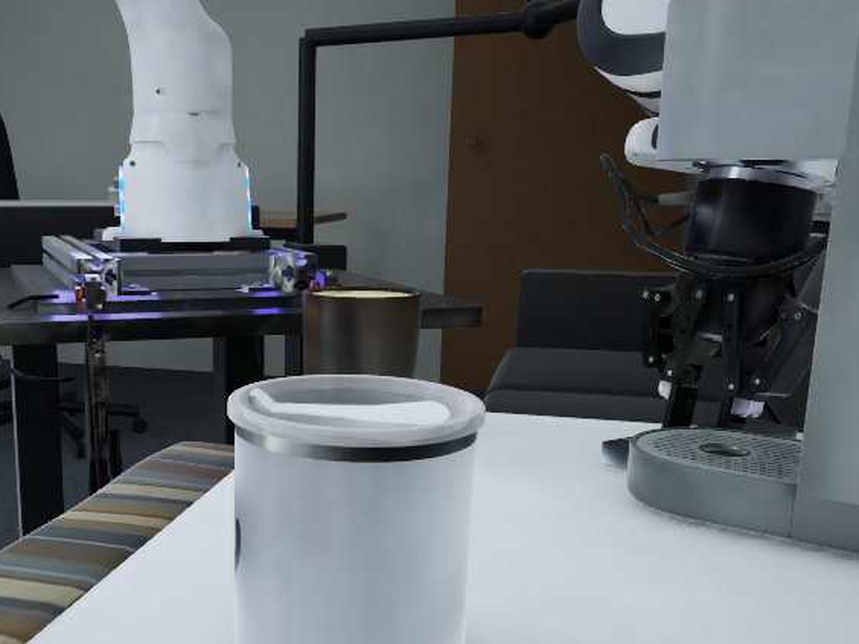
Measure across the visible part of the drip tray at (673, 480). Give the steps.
Actual size ≈ 9.6 cm
Edges: (627, 463), (796, 489)
Apparent size = √((796 − 627)² + (489 − 463)²) = 171 px
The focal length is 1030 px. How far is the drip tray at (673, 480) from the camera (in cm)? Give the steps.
Depth = focal length × actual size / apparent size = 1030 × 9.6 / 171 = 57.8 cm
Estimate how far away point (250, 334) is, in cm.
104.4
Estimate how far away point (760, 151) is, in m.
0.511
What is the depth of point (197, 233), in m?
1.125
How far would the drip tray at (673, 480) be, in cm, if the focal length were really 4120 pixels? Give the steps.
Depth = focal length × actual size / apparent size = 4120 × 9.6 / 171 = 231.3 cm
